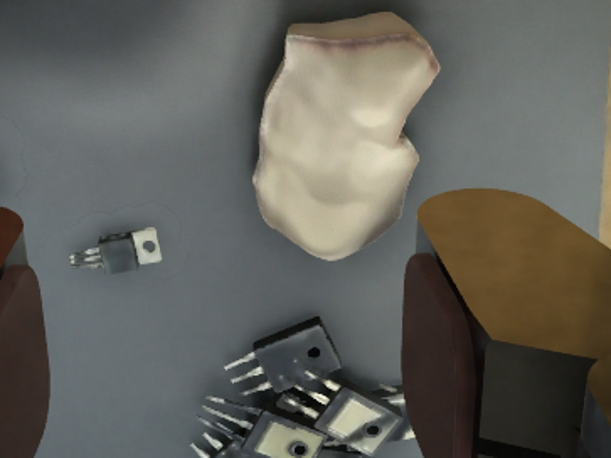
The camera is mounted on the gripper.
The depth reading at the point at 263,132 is 0.292 m.
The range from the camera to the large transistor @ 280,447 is 0.341 m.
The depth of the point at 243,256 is 0.326 m.
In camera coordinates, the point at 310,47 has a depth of 0.275 m.
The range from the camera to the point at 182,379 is 0.342 m.
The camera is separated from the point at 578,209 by 0.326 m.
